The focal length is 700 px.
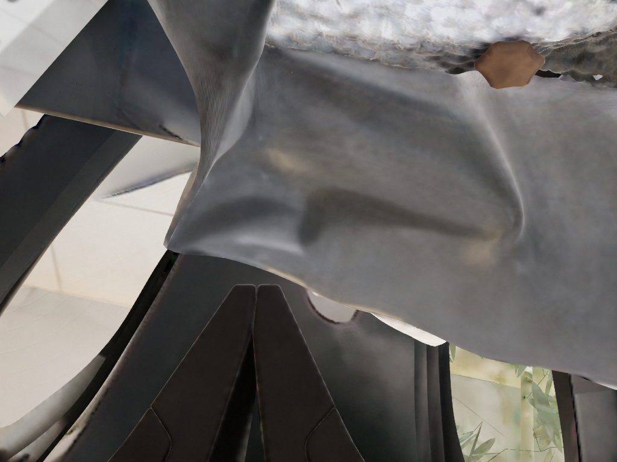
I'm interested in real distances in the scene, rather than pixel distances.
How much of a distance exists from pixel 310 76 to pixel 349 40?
2.2 cm

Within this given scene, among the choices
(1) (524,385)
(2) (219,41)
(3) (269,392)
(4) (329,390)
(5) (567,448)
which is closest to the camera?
(3) (269,392)

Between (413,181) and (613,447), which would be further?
(613,447)

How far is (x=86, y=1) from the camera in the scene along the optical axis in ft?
1.085

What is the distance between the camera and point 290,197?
29.3 centimetres

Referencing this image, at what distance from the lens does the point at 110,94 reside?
393 mm

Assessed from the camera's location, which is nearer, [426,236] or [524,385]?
[426,236]

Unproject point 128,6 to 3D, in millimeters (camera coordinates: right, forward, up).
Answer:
(-92, 358, 115)

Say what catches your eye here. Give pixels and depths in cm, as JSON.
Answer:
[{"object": "small brown stone", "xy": [508, 65], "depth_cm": 23.9}, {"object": "green bamboo plant", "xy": [542, 402], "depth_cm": 99.5}]

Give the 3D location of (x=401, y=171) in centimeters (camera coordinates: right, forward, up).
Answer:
(3.1, 23.6, 2.0)

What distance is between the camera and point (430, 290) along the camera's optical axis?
0.252 metres

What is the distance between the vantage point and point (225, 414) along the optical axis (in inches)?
4.00

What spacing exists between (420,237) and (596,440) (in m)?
0.173

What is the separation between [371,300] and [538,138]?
88 millimetres

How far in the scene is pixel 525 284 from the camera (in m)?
0.230

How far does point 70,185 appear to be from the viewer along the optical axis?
0.424 m

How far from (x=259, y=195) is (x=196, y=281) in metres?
0.173

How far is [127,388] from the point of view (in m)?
0.396
